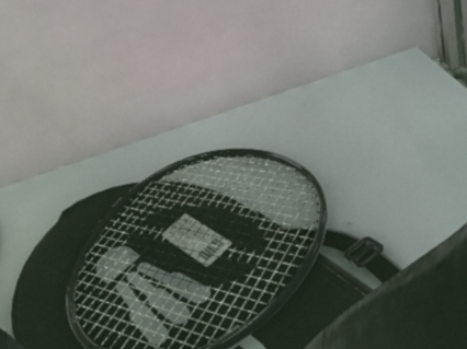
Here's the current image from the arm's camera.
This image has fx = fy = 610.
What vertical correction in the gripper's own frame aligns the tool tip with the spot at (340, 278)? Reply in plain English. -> In the tool frame, the vertical correction needed to align with the spot at (340, 278) is 15.7 cm down.
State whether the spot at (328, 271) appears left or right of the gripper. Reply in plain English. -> To reach the spot at (328, 271), the hand has to go right.
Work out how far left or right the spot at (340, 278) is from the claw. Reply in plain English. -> I need to move sideways to line up with the spot at (340, 278), and the move is 12.2 cm right.
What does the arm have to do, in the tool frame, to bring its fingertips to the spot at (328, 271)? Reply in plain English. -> In the gripper's frame, the offset from the fingertips to the spot at (328, 271) is 11.6 cm right, 15.6 cm down and 33.5 cm forward.
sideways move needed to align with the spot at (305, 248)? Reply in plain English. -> Lining my fingers up with the spot at (305, 248) takes a sideways move of 10.4 cm right.
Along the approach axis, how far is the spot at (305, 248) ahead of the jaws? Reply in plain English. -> Depth-wise, along the approach, the spot at (305, 248) lies in front of the fingers by 36.5 cm.
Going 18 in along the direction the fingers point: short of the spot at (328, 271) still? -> No
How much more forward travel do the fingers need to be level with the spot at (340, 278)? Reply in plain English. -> The gripper's remaining advance to be level with the spot at (340, 278) is 32.6 cm.
